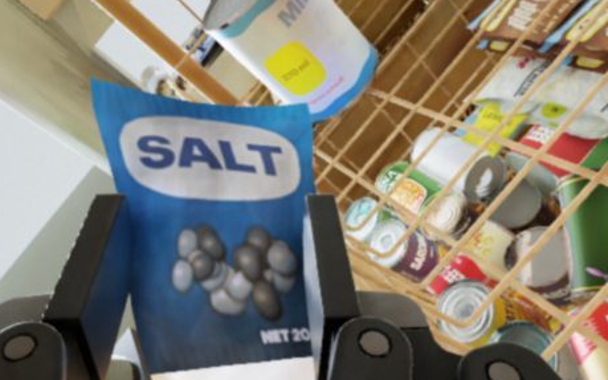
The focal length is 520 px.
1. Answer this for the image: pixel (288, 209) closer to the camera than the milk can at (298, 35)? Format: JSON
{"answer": true}
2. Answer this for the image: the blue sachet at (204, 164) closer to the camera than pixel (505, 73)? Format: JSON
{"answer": true}
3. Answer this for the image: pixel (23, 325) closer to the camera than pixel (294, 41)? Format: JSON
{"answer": true}
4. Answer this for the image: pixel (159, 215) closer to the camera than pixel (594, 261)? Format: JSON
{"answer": true}
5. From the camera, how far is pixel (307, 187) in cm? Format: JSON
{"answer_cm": 13.8}
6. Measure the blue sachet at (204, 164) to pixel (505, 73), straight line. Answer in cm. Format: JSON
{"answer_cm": 46.1}
